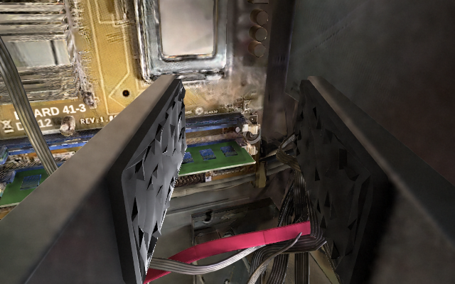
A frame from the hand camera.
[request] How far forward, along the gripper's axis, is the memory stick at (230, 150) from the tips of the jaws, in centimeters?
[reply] 8.9 cm
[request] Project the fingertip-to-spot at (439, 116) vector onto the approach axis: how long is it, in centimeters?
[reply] 2.2 cm
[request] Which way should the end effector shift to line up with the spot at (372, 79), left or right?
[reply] Right
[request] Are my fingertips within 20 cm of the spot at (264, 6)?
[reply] Yes
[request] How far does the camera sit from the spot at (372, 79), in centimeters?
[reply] 14.0 cm
